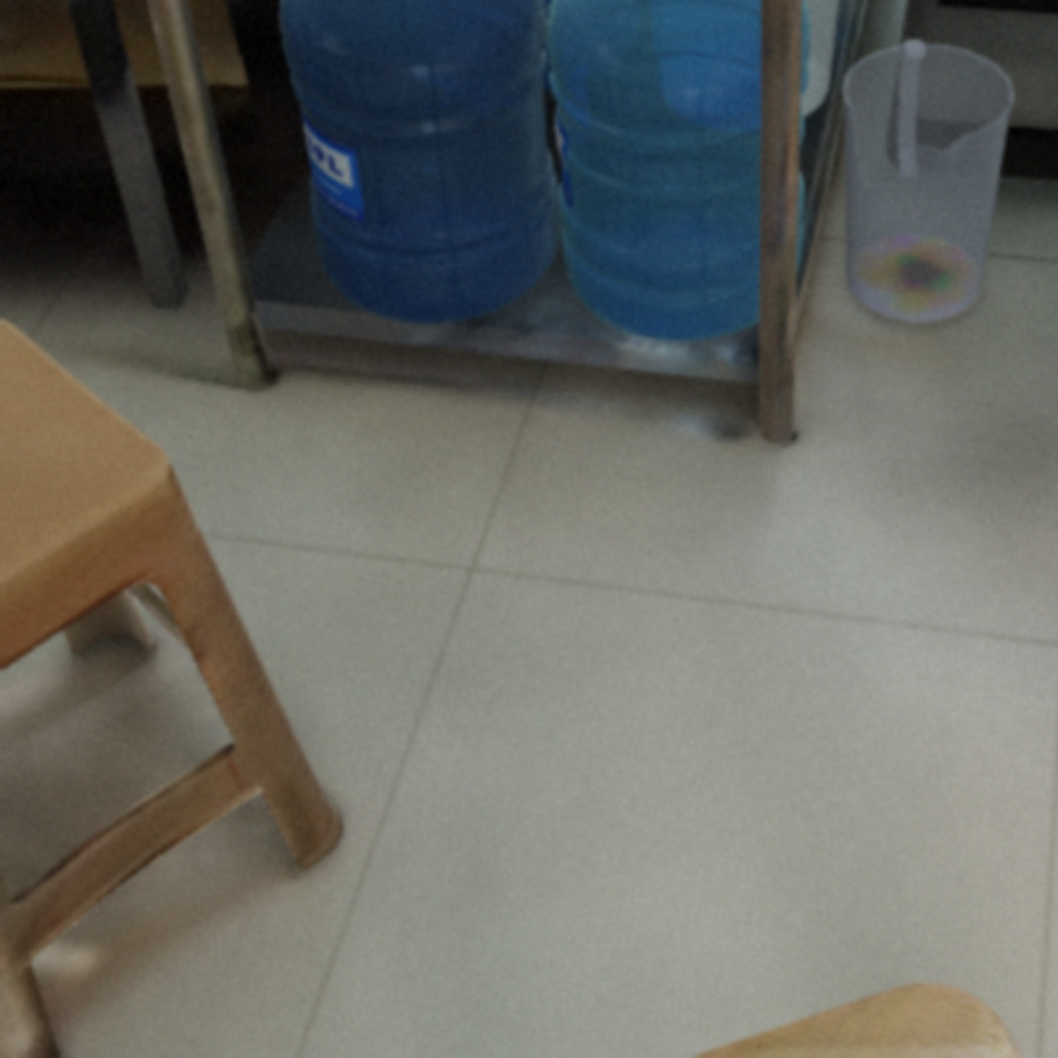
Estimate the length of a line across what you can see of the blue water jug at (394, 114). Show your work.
Physical size ≈ 24.9 cm
Edges: (303, 128), (543, 93)
Size in the image = √((543 - 303)² + (128 - 93)²) = 243 px
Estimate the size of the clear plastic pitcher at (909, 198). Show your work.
Physical size ≈ 31.2 cm
Edges: (890, 318), (935, 45)
Size in the image = √((935 - 890)² + (318 - 45)²) = 277 px
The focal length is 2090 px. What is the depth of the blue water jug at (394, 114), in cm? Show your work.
Depth = focal length · physical size / size in the image = 2090 · 24.9 / 243 = 214.2 cm
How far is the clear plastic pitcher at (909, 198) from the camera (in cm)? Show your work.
Depth = focal length · physical size / size in the image = 2090 · 31.2 / 277 = 235.4 cm
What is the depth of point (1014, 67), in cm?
244.5
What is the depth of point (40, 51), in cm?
262.3
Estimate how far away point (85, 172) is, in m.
2.643
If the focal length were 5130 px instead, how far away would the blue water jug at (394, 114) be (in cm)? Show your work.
Depth = focal length · physical size / size in the image = 5130 · 24.9 / 243 = 525.7 cm
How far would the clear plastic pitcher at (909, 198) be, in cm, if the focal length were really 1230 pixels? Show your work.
Depth = focal length · physical size / size in the image = 1230 · 31.2 / 277 = 138.5 cm
